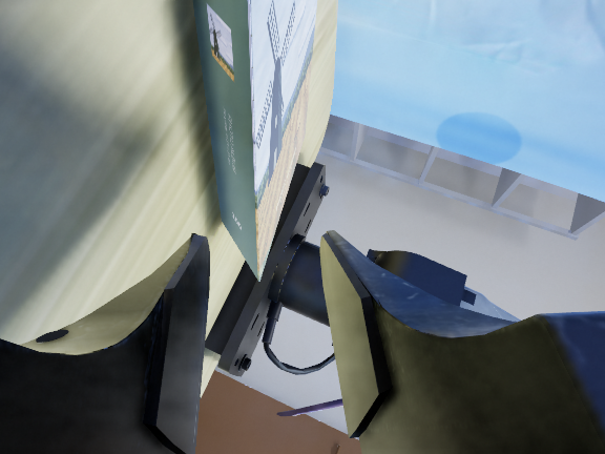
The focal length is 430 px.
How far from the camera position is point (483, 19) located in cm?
34.1

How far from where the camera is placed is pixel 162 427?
8.2cm

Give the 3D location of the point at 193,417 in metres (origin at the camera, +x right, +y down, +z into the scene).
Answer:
(-0.030, 0.052, 0.115)

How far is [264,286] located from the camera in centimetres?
34.5

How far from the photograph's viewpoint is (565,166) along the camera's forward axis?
444 mm

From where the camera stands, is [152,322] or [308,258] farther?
[308,258]

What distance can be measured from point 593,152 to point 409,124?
0.175m

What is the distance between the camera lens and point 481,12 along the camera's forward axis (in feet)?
1.104

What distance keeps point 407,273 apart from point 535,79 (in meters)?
0.203

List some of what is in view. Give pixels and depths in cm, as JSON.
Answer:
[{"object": "landscape photo album", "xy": [249, 164], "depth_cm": 17.6}]

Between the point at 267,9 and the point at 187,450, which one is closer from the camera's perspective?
the point at 187,450

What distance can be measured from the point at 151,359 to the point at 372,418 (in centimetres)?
5.4

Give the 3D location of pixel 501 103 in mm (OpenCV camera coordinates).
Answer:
(185, -115, 407)

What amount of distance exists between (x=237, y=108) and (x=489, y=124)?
351 mm

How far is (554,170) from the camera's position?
1.495 feet

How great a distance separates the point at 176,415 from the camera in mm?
95

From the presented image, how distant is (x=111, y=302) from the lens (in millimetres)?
90

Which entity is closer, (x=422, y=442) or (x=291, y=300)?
(x=422, y=442)
